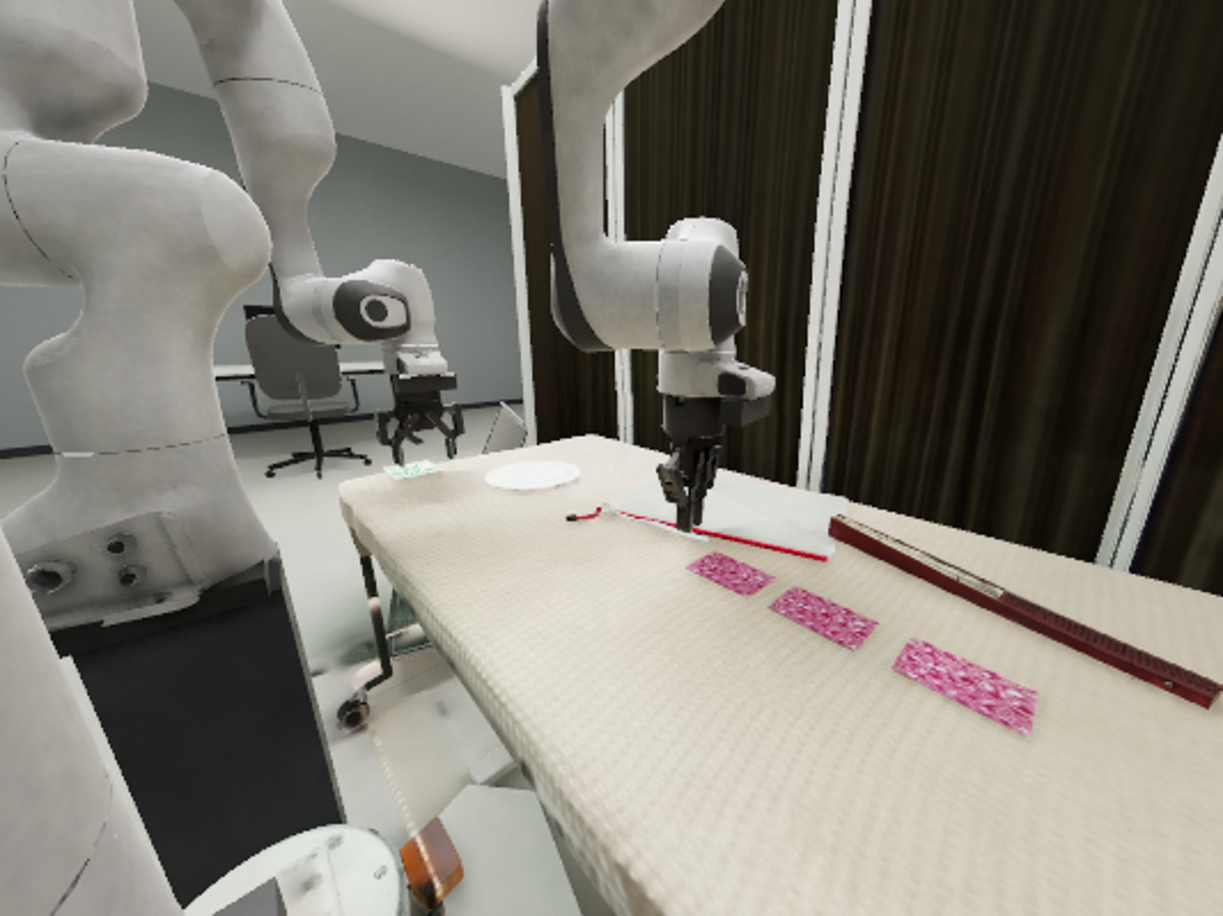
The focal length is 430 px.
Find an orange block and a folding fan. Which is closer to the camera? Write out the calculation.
Orange block: at (430, 875), depth ≈ 77.1 cm
Folding fan: at (1033, 614), depth ≈ 39.8 cm
Comparison: 39.8 < 77.1
Closer: folding fan
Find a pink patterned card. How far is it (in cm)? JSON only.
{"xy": [726, 577], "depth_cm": 47.4}
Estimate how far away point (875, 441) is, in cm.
86.4
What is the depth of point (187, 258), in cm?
36.1
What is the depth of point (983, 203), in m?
0.687
